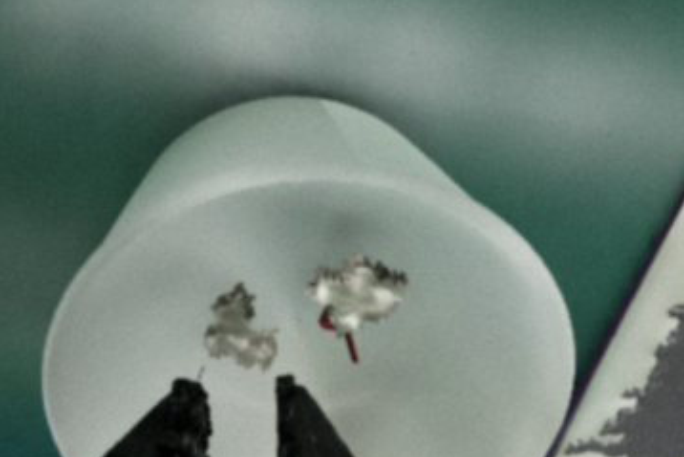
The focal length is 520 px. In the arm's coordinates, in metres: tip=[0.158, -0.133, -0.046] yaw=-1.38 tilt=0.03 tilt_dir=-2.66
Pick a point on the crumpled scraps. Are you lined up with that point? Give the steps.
Crumpled scraps: at (348, 289)
Where the gripper would land: (246, 338)
Gap right in the picture ≈ 0.021 m
Gap up in the picture ≈ 0.011 m
Picture right, in the arm's axes = (cos(yaw), sin(yaw)) = (cos(-1.38), sin(-1.38)) = (0.190, -0.982)
Picture up, in the arm's axes = (-sin(yaw), cos(yaw)) = (0.982, 0.190)
Move = gap right × picture right + gap up × picture up = 0.021 × (0.190, -0.982) + 0.011 × (0.982, 0.190) = (0.015, -0.019) m
Target = tip + move = (0.158, -0.133) + (0.015, -0.019) = (0.173, -0.152) m
Distance to move = √(0.015² + (-0.019)²) = 0.024 m
Lined up (within 0.02 m)? 0.024 ≥ 0.02, so no
